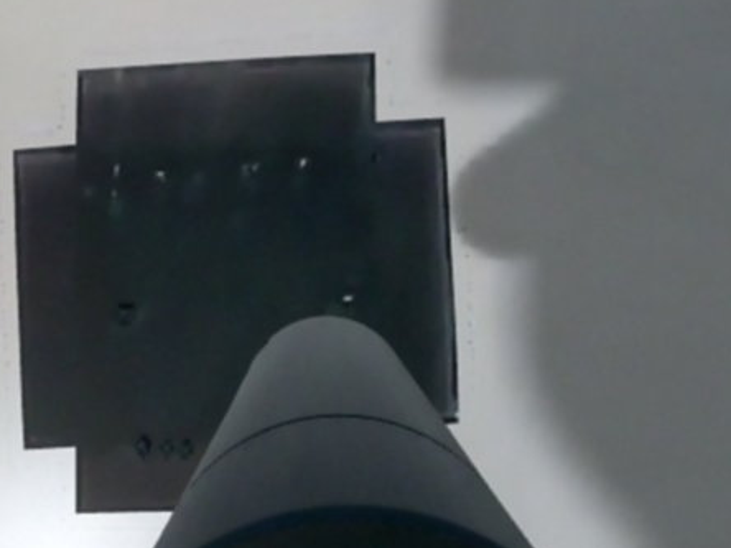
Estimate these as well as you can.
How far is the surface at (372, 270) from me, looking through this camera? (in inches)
15.1in

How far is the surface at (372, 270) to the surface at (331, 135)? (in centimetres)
4.8cm

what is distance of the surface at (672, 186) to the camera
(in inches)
15.1in

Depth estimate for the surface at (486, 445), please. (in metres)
0.383m

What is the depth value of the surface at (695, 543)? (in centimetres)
38.2cm

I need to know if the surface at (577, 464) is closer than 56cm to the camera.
yep

